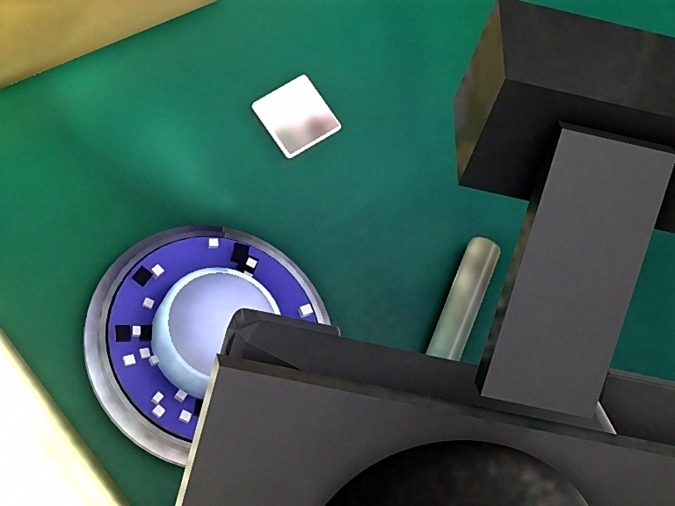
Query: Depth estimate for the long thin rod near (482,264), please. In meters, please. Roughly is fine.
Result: 0.65 meters from the camera.
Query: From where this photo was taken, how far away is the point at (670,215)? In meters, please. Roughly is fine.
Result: Roughly 0.43 meters from the viewpoint.
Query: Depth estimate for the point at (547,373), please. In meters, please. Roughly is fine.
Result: It's about 0.43 meters away.
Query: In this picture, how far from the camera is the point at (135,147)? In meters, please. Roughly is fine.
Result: Maybe 0.65 meters.
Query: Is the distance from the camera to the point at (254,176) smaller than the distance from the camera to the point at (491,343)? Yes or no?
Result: no
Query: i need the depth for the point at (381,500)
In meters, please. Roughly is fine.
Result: It's roughly 0.43 meters from the lens.
